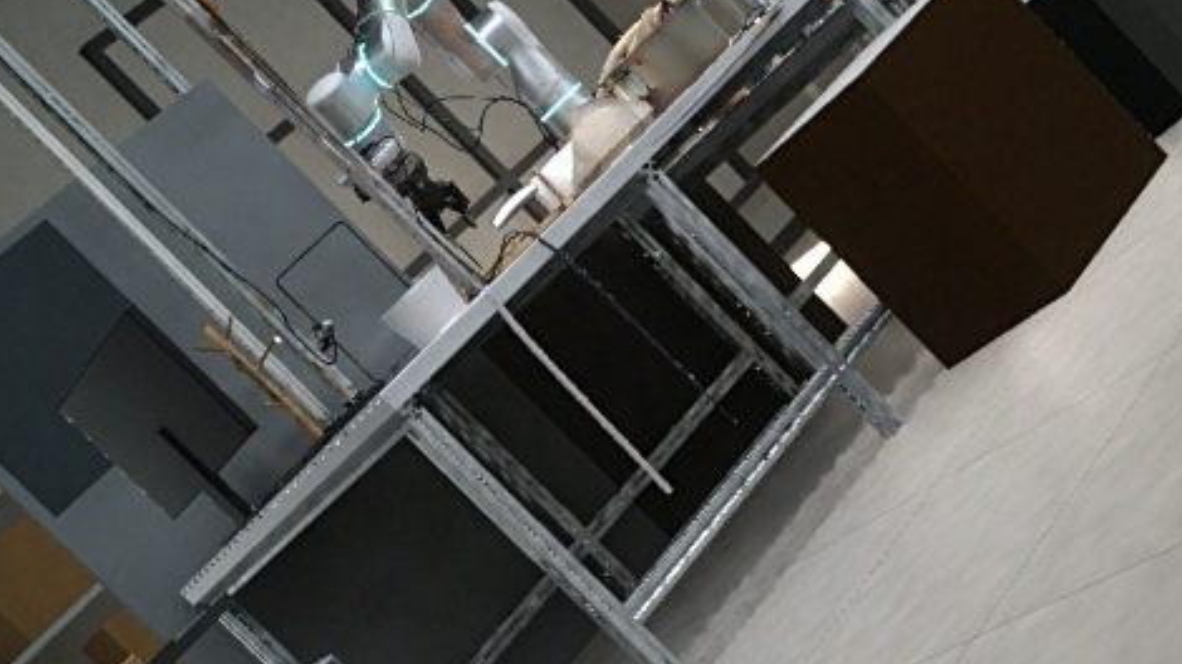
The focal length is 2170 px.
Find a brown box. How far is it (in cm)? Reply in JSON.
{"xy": [954, 101], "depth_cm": 399.7}
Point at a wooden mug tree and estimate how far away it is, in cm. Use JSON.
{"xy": [245, 368], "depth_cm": 468.7}
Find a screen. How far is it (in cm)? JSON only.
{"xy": [174, 461], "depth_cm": 423.9}
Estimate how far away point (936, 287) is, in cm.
413.7
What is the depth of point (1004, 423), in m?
3.544
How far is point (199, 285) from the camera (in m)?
4.809
